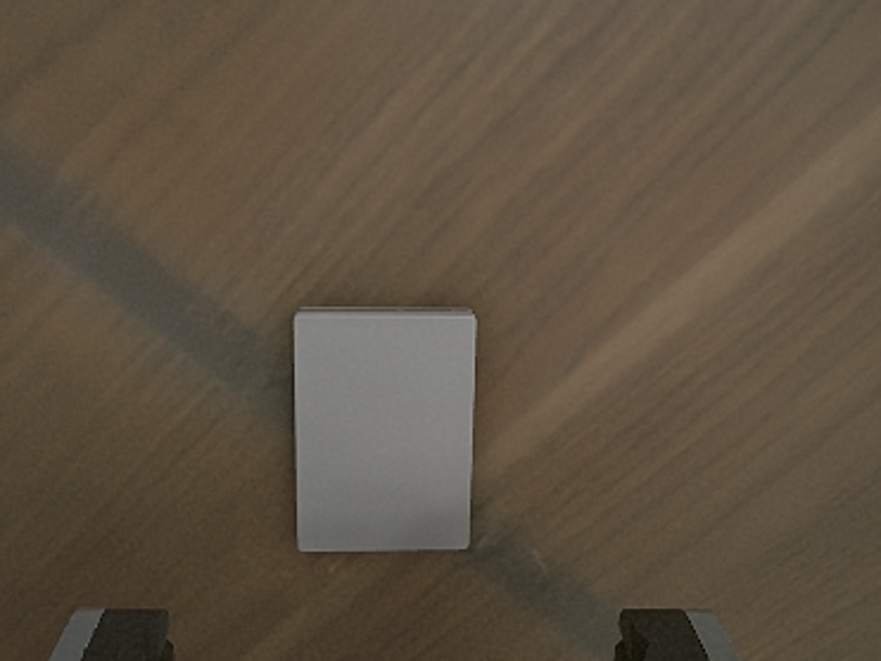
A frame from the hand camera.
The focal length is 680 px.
Query: What's the grasp width for the thin rectangular slab at (412, 467)? (Unit: centimetres)
Result: It measures about 5.3 cm.
Query: distance from camera to the thin rectangular slab at (412, 467)? (Unit: centimetres)
Result: 20.5 cm, roughly.
